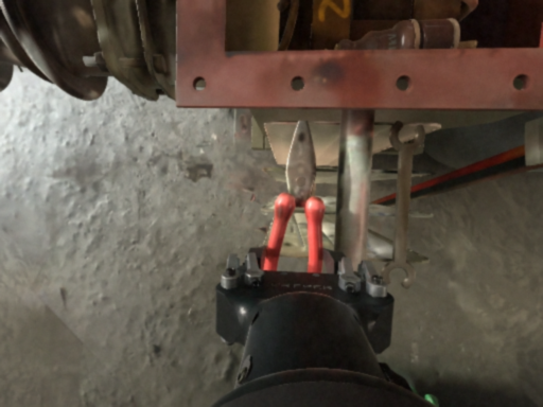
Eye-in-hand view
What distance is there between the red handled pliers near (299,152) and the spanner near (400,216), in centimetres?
13.3 cm
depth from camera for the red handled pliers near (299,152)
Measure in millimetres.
212 mm
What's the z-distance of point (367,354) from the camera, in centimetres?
6.3 cm
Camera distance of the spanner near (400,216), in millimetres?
238 mm
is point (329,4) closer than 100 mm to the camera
No
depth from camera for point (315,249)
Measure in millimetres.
215 mm
